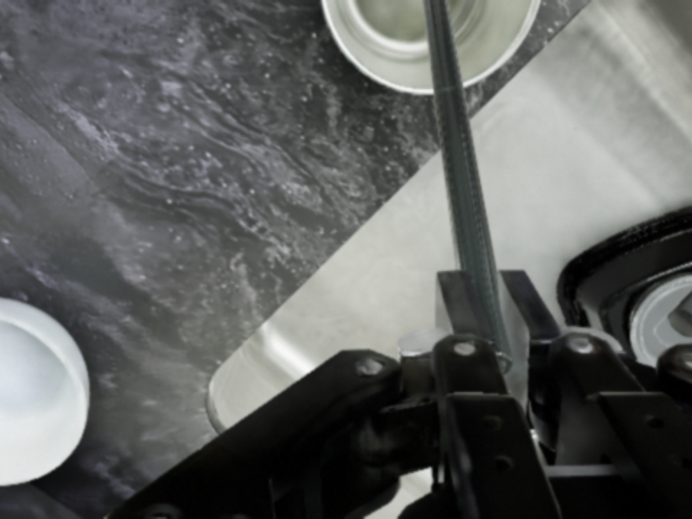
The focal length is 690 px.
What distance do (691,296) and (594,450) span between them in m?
0.474

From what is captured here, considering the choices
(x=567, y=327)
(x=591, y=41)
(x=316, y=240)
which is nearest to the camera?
(x=567, y=327)

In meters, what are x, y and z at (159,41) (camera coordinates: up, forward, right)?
(0.118, 0.375, -0.101)

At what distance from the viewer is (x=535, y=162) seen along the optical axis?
1.807 feet

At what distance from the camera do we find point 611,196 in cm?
56.2

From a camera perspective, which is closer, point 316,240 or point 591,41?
point 316,240

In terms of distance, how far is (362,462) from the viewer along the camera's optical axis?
12.7cm

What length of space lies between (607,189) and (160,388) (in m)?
0.376

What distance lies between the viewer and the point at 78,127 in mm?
391

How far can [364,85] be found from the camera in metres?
0.385

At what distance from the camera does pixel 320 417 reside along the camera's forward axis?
0.110m

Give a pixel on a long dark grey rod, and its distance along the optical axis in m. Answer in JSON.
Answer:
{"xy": [436, 15], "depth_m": 0.261}

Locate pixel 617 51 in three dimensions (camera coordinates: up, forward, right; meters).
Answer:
(0.156, 0.519, 0.204)

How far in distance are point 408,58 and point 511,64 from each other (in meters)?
0.063

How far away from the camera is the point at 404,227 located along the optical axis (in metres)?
0.568

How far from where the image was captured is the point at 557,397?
0.418 feet

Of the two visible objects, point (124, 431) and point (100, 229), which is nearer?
point (100, 229)

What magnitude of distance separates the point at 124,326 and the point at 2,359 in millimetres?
79
